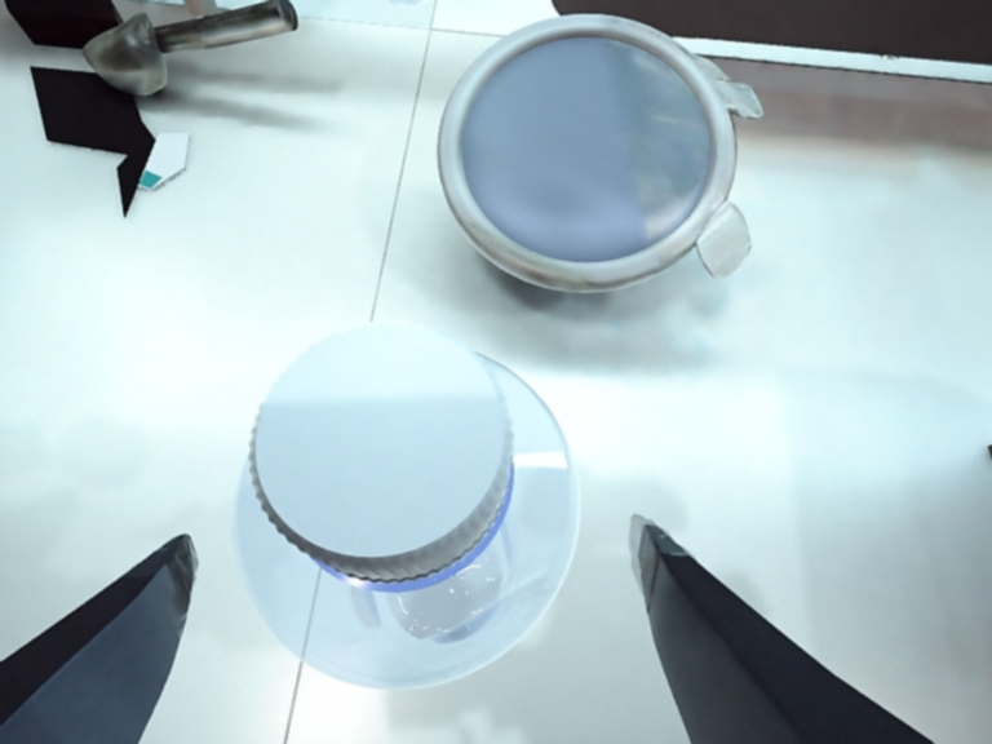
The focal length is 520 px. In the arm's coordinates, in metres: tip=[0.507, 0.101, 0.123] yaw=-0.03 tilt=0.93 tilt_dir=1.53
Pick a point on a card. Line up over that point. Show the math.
Card: at (164, 158)
Where the gripper would land: (447, 586)
Error right in the picture: about -0.201 m
Error up in the picture: about 0.298 m
Picture right, in the arm's axes = (cos(yaw), sin(yaw)) = (cos(-0.03), sin(-0.03)) = (1.000, -0.030)
Picture up, in the arm's axes = (-sin(yaw), cos(yaw)) = (0.030, 1.000)
Move = error right * picture right + error up * picture up = -0.201 * (1.000, -0.030) + 0.298 * (0.030, 1.000) = (-0.192, 0.304) m
New position = tip + move = (0.507, 0.101) + (-0.192, 0.304) = (0.315, 0.405) m
Distance to move = sqrt((-0.192)^2 + 0.304^2) = 0.360 m
Lined up before the move (within 0.02 m)? 0.360 >= 0.02, so no
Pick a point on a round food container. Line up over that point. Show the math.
Round food container: at (599, 110)
Where the gripper would land: (447, 586)
Error right in the picture: about 0.091 m
Error up in the picture: about 0.239 m
Picture right, in the arm's axes = (cos(yaw), sin(yaw)) = (cos(-0.03), sin(-0.03)) = (1.000, -0.030)
Picture up, in the arm's axes = (-sin(yaw), cos(yaw)) = (0.030, 1.000)
Move = error right * picture right + error up * picture up = 0.091 * (1.000, -0.030) + 0.239 * (0.030, 1.000) = (0.098, 0.236) m
New position = tip + move = (0.507, 0.101) + (0.098, 0.236) = (0.605, 0.337) m
Distance to move = sqrt(0.098^2 + 0.236^2) = 0.256 m
Lined up before the move (within 0.02 m)? 0.256 >= 0.02, so no
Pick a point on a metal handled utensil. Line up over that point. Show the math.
Metal handled utensil: at (132, 58)
Where the gripper would land: (447, 586)
Error right in the picture: about -0.219 m
Error up in the picture: about 0.358 m
Picture right, in the arm's axes = (cos(yaw), sin(yaw)) = (cos(-0.03), sin(-0.03)) = (1.000, -0.030)
Picture up, in the arm's axes = (-sin(yaw), cos(yaw)) = (0.030, 1.000)
Move = error right * picture right + error up * picture up = -0.219 * (1.000, -0.030) + 0.358 * (0.030, 1.000) = (-0.208, 0.365) m
New position = tip + move = (0.507, 0.101) + (-0.208, 0.365) = (0.299, 0.466) m
Distance to move = sqrt((-0.208)^2 + 0.365^2) = 0.420 m
Lined up before the move (within 0.02 m)? 0.420 >= 0.02, so no
